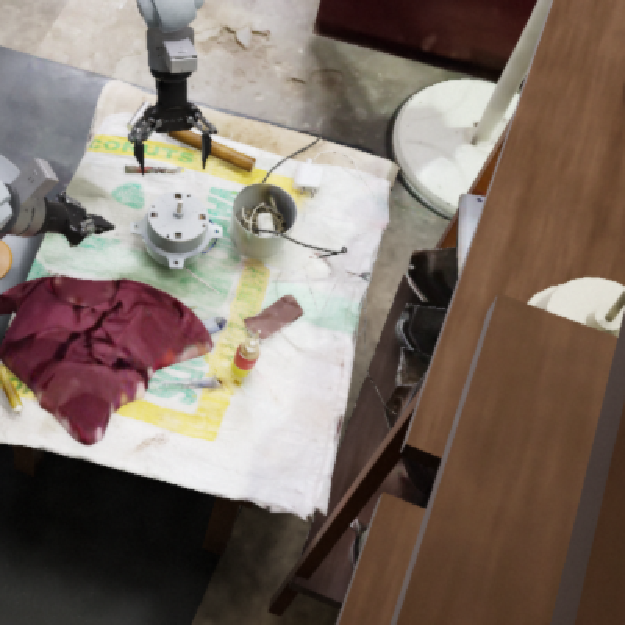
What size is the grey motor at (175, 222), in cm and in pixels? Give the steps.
Physical span ≈ 10.1 cm
Endpoints: (146, 222), (207, 222)
Apparent span = 207 − 146 = 61 px
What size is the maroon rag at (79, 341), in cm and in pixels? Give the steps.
Physical span ≈ 26.3 cm
Endpoints: (27, 385), (150, 285)
Apparent span = √((150 − 27)² + (385 − 285)²) = 159 px
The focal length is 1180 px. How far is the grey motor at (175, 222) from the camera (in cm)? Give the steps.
Depth = focal length × physical span ÷ apparent span = 1180 × 10.1 ÷ 61 = 195.4 cm
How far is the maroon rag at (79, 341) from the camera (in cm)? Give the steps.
Depth = focal length × physical span ÷ apparent span = 1180 × 26.3 ÷ 159 = 195.2 cm
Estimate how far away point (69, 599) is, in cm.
205.3
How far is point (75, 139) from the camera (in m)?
2.572
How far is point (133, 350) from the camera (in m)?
1.874
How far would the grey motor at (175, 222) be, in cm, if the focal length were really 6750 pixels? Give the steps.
Depth = focal length × physical span ÷ apparent span = 6750 × 10.1 ÷ 61 = 1117.6 cm
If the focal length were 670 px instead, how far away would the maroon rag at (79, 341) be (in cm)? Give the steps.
Depth = focal length × physical span ÷ apparent span = 670 × 26.3 ÷ 159 = 110.8 cm
